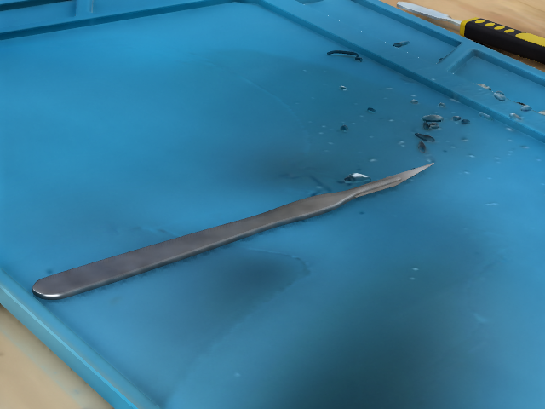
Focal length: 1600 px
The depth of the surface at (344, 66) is twenty-three inches.
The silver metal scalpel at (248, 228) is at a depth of eighteen inches.
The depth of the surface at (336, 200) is nineteen inches.
